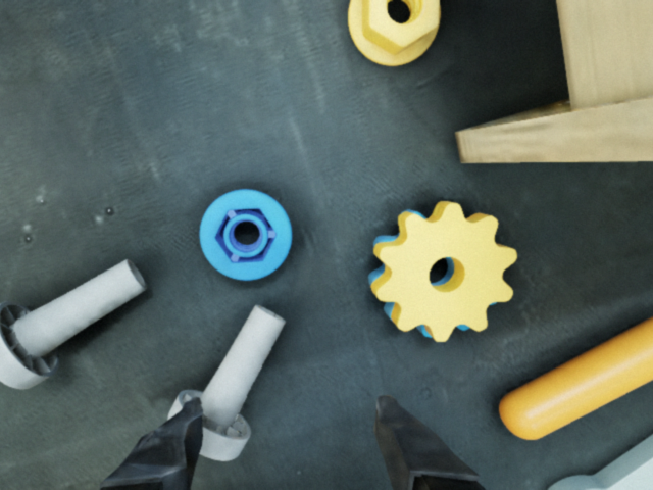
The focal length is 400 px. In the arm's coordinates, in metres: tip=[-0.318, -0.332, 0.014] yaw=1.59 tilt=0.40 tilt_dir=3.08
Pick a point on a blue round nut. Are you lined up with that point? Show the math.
Blue round nut: at (268, 244)
Spot straight below the gripper: (282, 324)
Gap right in the image ≈ -0.005 m
Gap up in the image ≈ 0.036 m
Image right, in the arm's axes = (cos(yaw), sin(yaw)) = (cos(1.59), sin(1.59)) = (-0.019, 1.000)
Image up, in the arm's axes = (-sin(yaw), cos(yaw)) = (-1.000, -0.019)
Move = gap right × image right + gap up × image up = -0.005 × (-0.019, 1.000) + 0.036 × (-1.000, -0.019) = (-0.036, -0.006) m
Target = tip + move = (-0.318, -0.332) + (-0.036, -0.006) = (-0.354, -0.338) m
Length of the move = √((-0.036)² + (-0.006)²) = 0.036 m
Lined up (within 0.02 m)? 0.036 ≥ 0.02, so no
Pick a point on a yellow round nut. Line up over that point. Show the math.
Yellow round nut: at (393, 48)
Spot straight below the gripper: (282, 324)
Gap right in the image ≈ 0.040 m
Gap up in the image ≈ 0.107 m
Image right, in the arm's axes = (cos(yaw), sin(yaw)) = (cos(1.59), sin(1.59)) = (-0.019, 1.000)
Image up, in the arm's axes = (-sin(yaw), cos(yaw)) = (-1.000, -0.019)
Move = gap right × image right + gap up × image up = 0.040 × (-0.019, 1.000) + 0.107 × (-1.000, -0.019) = (-0.108, 0.038) m
Target = tip + move = (-0.318, -0.332) + (-0.108, 0.038) = (-0.426, -0.294) m
Length of the move = √((-0.108)² + 0.038²) = 0.114 m
Lined up to begin with (within 0.02 m)? 0.114 ≥ 0.02, so no
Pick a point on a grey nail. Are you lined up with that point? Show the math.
Grey nail: at (218, 436)
Spot straight below the gripper: (282, 324)
Gap right in the image ≈ -0.024 m
Gap up in the image ≈ -0.030 m
Image right, in the arm's axes = (cos(yaw), sin(yaw)) = (cos(1.59), sin(1.59)) = (-0.019, 1.000)
Image up, in the arm's axes = (-sin(yaw), cos(yaw)) = (-1.000, -0.019)
Move = gap right × image right + gap up × image up = -0.024 × (-0.019, 1.000) + (-0.030) × (-1.000, -0.019) = (0.030, -0.023) m
Target = tip + move = (-0.318, -0.332) + (0.030, -0.023) = (-0.288, -0.355) m
Length of the move = √(0.030² + (-0.023)²) = 0.038 m
Lined up (within 0.02 m)? 0.038 ≥ 0.02, so no
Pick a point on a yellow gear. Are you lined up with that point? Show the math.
Yellow gear: at (435, 303)
Spot straight below the gripper: (282, 324)
Gap right in the image ≈ 0.057 m
Gap up in the image ≈ 0.015 m
Image right, in the arm's axes = (cos(yaw), sin(yaw)) = (cos(1.59), sin(1.59)) = (-0.019, 1.000)
Image up, in the arm's axes = (-sin(yaw), cos(yaw)) = (-1.000, -0.019)
Move = gap right × image right + gap up × image up = 0.057 × (-0.019, 1.000) + 0.015 × (-1.000, -0.019) = (-0.016, 0.057) m
Target = tip + move = (-0.318, -0.332) + (-0.016, 0.057) = (-0.334, -0.275) m
Length of the move = √((-0.016)² + 0.057²) = 0.059 m
Lined up (within 0.02 m)? 0.059 ≥ 0.02, so no
